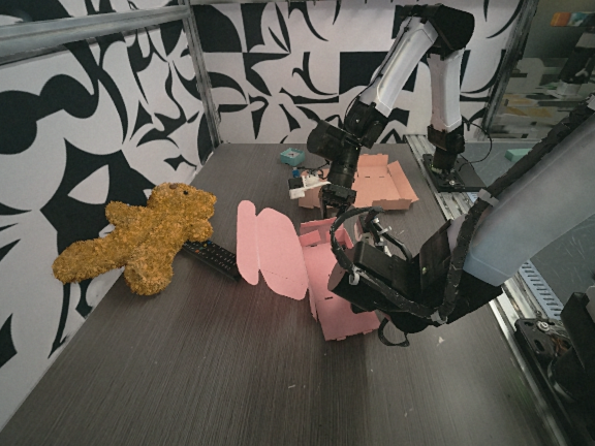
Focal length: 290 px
The distance from the spot at pixel <533, 303> to the black remote control at <222, 262> is 58.8 cm.
The estimated depth of the spot at pixel <247, 342> from the camera is 47.8 cm.
From the viewpoint of this photo, the black remote control at <222, 262> is 59.3 cm away.
Checking the spot at pixel <90, 361> against the brown teddy bear at <155, 242>, the farther from the camera turns out to be the brown teddy bear at <155, 242>.
